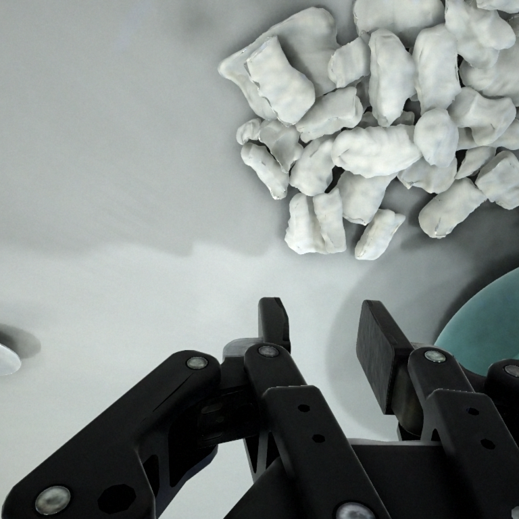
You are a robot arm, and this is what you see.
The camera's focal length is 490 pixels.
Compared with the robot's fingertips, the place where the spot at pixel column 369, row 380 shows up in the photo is lower.
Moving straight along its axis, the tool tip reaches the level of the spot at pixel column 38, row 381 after 0.08 meters.
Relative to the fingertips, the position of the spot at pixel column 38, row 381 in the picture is lower.
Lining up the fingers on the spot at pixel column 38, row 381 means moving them 0.14 meters to the left and 0.08 meters down.
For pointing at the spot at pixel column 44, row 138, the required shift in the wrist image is up.
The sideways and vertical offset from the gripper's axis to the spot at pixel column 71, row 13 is 0.09 meters to the left and 0.10 meters up.
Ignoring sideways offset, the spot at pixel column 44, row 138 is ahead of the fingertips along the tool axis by 0.05 meters.
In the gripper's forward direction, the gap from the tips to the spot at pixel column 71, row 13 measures 0.04 meters.
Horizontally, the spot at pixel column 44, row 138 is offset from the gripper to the left.
